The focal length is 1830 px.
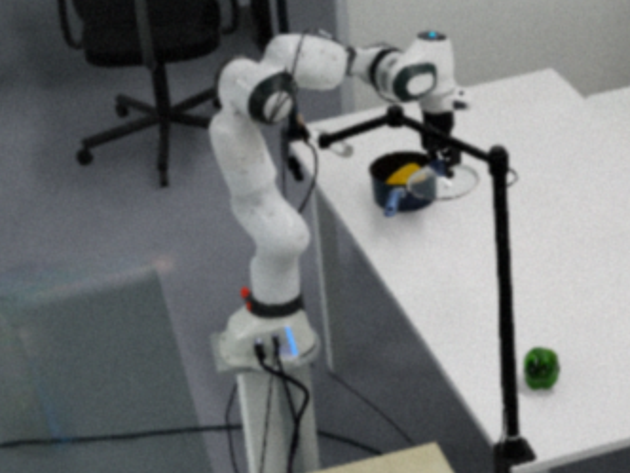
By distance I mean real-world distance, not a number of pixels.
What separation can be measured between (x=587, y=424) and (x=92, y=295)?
2388 mm

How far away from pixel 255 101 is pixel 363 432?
145.0 cm

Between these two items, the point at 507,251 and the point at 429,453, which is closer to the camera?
the point at 507,251

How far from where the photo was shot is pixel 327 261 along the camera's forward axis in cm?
508.8

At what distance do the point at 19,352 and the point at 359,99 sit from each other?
128.2 centimetres

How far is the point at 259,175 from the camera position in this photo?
399.0cm

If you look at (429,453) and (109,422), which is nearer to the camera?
(429,453)

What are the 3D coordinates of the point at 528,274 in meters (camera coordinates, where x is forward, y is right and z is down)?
(4.237, 0.494, 0.088)

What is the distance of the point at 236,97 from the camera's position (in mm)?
3918

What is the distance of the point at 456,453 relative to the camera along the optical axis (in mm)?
4916

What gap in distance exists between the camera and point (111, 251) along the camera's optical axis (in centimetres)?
597.5

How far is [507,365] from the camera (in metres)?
3.55

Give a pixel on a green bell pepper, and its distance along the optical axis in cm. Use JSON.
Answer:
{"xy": [539, 359], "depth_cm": 382.2}

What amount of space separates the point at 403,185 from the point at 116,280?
5.287 feet

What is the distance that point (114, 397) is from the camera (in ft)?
17.29

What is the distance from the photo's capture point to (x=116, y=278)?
5830mm

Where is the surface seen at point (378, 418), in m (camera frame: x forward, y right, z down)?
(5.076, 0.176, 0.505)
